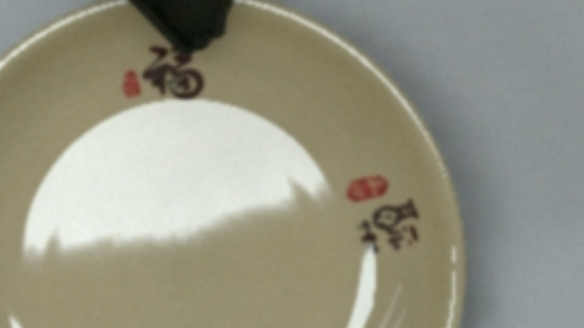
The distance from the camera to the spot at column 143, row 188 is 766 mm.
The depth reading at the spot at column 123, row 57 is 763 mm.
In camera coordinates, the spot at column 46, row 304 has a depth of 766 mm.
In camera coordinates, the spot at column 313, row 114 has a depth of 765 mm.
